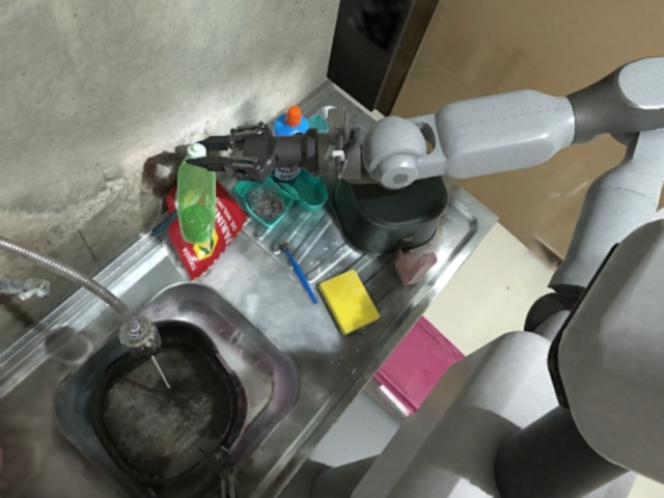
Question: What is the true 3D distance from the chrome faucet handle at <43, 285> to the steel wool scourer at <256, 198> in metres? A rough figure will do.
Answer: 0.51 meters

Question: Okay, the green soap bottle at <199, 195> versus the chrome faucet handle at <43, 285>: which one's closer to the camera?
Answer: the chrome faucet handle

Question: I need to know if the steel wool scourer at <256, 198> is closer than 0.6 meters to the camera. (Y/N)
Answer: N

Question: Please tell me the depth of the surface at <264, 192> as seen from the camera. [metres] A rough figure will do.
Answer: 1.16 meters

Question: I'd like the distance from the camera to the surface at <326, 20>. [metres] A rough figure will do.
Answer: 1.15 meters

